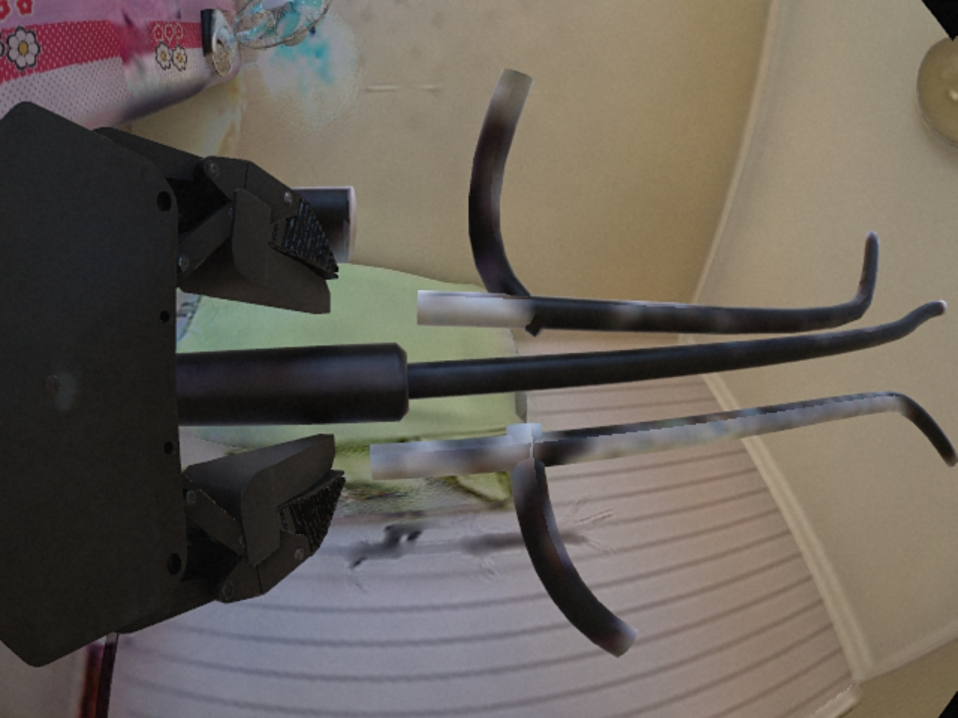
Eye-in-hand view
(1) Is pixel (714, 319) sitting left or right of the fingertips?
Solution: Right
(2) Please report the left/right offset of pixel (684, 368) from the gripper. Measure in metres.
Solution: Right 0.167m
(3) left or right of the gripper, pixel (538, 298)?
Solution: Right
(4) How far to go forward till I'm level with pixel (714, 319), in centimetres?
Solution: Approx. 3.4cm
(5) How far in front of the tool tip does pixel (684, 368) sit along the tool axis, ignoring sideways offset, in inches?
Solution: Approx. 0.9in
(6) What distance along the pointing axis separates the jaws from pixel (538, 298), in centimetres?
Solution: Approx. 1.4cm
